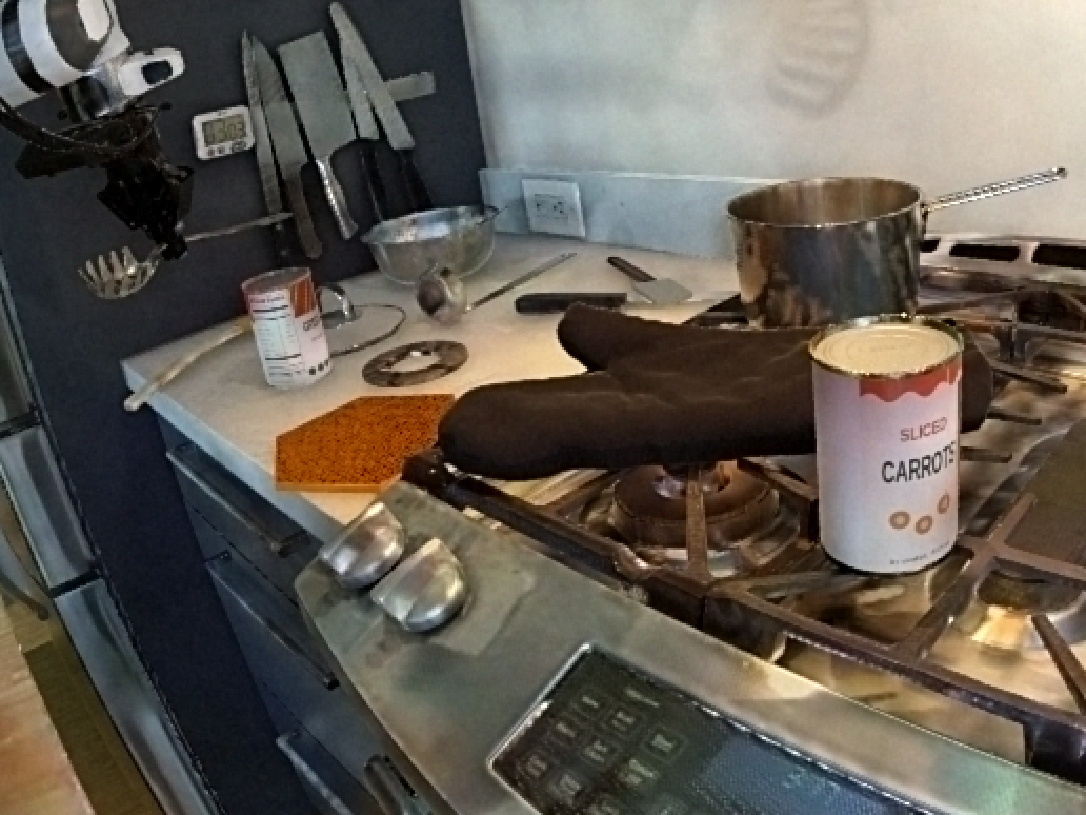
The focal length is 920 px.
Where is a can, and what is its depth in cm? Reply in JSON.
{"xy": [870, 449], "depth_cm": 40.6}
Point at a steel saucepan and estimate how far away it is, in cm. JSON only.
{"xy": [811, 272], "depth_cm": 69.2}
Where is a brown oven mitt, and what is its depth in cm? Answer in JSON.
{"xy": [636, 420], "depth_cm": 55.8}
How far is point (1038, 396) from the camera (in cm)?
71.6
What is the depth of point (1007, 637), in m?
0.46
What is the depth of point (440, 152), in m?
1.41
